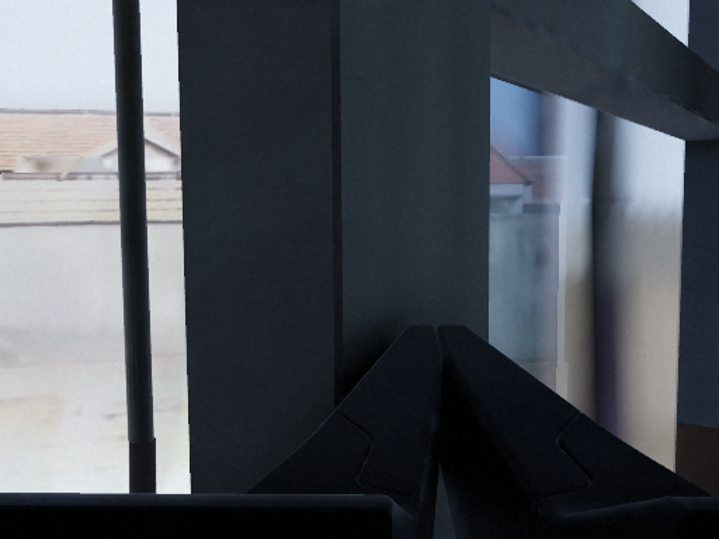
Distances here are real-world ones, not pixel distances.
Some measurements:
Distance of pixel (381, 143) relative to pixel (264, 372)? 3.8 centimetres
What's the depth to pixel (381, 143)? 10.9 centimetres
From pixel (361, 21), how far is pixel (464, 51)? 3.1 centimetres
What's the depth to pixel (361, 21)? 10.4 centimetres
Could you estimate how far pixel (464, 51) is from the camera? 12.9 centimetres
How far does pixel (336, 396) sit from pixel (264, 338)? 1.5 centimetres
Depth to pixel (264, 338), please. 11.1 centimetres
